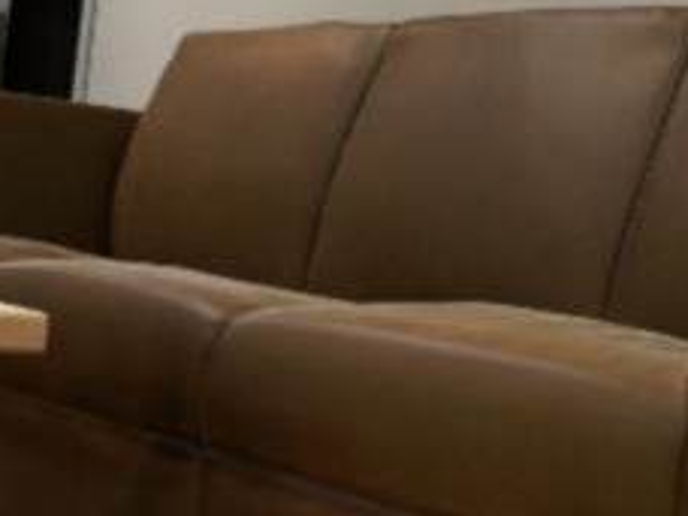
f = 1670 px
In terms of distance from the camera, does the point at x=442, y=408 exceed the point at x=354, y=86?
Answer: No.
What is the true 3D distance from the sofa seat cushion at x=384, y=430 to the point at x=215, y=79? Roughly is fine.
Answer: 5 ft.
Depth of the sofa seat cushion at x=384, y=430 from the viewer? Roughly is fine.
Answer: 5 ft.
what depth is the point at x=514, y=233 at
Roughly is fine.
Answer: 7 ft.
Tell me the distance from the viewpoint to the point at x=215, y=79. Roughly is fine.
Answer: 9 ft.
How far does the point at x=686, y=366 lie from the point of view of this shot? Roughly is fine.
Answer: 4 ft.
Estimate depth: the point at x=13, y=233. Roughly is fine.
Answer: 9 ft.
